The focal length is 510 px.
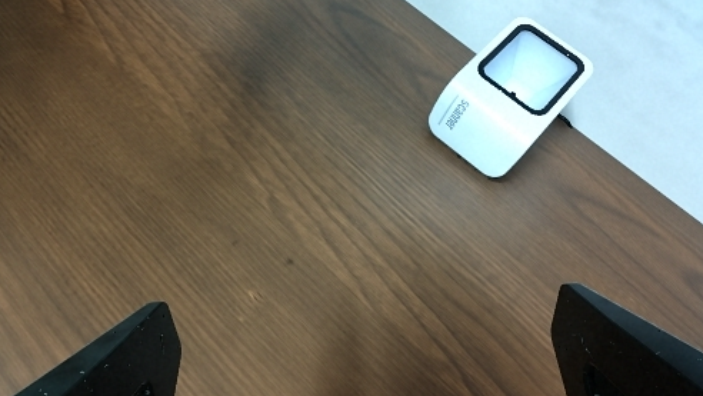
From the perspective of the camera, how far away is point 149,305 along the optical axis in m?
0.090

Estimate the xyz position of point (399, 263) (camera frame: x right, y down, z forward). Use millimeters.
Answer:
(35, 49, 375)

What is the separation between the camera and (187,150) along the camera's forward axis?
0.377m

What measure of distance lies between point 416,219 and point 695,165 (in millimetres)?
317

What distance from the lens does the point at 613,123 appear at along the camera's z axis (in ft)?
1.776

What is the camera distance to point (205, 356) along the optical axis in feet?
0.951

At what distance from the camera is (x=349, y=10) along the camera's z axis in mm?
570

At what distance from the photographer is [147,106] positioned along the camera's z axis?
391mm

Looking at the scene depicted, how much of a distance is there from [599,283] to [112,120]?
0.411m

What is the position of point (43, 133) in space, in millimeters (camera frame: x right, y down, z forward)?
(-211, -44, 346)

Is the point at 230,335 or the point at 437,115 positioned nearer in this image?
the point at 230,335

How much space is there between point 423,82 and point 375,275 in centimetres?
25.1

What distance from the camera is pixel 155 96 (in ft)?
1.310

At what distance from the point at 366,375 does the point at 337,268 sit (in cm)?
7.6

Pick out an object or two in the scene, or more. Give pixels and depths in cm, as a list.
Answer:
- white barcode scanner [497,87]: 44.2 cm

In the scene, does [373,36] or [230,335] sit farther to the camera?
[373,36]

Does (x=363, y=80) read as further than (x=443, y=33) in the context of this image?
No

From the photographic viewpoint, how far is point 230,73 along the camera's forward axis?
444mm
